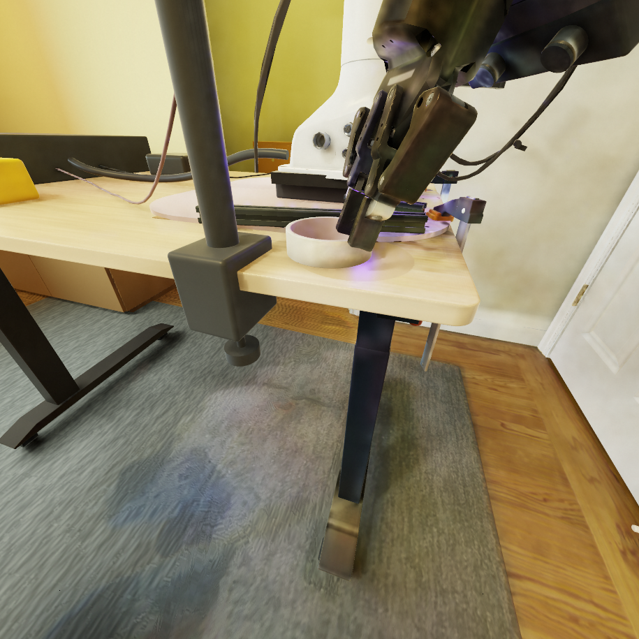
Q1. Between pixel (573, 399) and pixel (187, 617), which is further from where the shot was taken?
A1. pixel (573, 399)

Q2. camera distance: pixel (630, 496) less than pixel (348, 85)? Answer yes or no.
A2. no

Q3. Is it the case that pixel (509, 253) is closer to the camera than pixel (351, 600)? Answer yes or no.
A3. no

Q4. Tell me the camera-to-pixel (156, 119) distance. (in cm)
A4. 136.3

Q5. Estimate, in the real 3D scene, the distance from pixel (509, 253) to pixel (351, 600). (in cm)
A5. 135.3

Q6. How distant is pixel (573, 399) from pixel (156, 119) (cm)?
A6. 232.3

